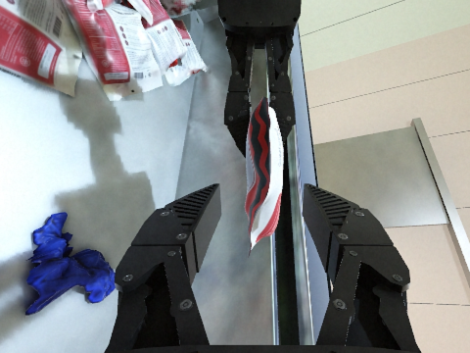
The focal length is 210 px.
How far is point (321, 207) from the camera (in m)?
0.12
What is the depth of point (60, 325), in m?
0.27
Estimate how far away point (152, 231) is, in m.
0.10
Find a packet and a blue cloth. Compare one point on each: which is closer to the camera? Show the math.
Packet: at (122, 53), depth ≈ 37.6 cm
Blue cloth: at (56, 277), depth ≈ 24.8 cm
Comparison: 24.8 < 37.6
Closer to the camera: blue cloth
